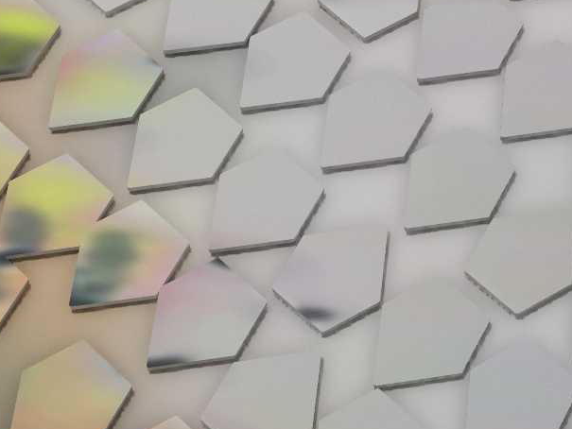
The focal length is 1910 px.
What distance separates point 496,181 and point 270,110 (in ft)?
0.349

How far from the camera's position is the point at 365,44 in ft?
2.876

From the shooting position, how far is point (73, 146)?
2.787 ft

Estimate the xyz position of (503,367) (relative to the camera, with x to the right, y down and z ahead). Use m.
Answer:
(0.091, 0.064, 0.799)

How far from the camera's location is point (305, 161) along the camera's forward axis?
849 mm

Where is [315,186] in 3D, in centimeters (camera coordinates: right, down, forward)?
(1.3, -1.2, 83.8)

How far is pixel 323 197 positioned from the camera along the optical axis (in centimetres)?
84.1

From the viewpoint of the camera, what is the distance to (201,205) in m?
0.838

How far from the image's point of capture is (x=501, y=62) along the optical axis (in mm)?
869

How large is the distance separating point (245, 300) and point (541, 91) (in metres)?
0.168

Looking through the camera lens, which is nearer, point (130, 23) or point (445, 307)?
point (445, 307)

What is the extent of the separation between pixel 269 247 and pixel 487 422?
122 mm

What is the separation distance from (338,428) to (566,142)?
0.173m

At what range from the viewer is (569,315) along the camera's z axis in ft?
2.675

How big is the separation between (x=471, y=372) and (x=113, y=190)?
0.578ft

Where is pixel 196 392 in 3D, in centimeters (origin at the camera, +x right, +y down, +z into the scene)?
(-3.7, 7.4, 79.7)

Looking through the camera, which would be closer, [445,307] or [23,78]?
[445,307]

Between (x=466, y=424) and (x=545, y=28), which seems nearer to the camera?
(x=466, y=424)

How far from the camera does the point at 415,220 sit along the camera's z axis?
2.724ft

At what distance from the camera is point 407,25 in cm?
88.2

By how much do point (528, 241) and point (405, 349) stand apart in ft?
0.246
